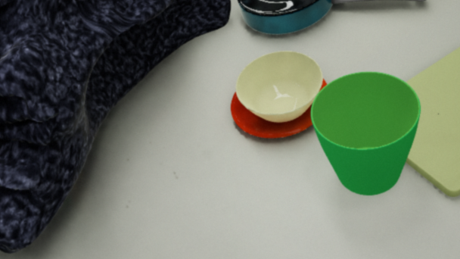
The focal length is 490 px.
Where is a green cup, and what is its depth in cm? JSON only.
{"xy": [380, 117], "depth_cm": 40.3}
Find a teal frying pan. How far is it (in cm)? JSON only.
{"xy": [296, 18], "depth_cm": 54.1}
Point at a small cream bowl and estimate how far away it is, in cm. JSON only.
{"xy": [289, 95], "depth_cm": 49.2}
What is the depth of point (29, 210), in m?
0.417
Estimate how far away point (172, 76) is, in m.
0.573
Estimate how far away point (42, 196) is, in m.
0.410
